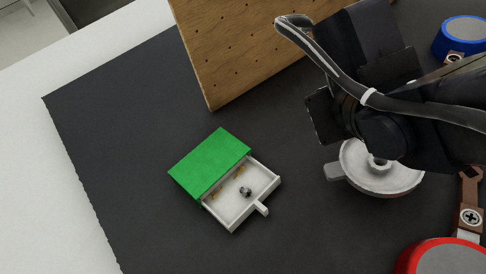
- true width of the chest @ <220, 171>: 16.7 centimetres
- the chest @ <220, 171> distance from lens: 51.5 centimetres
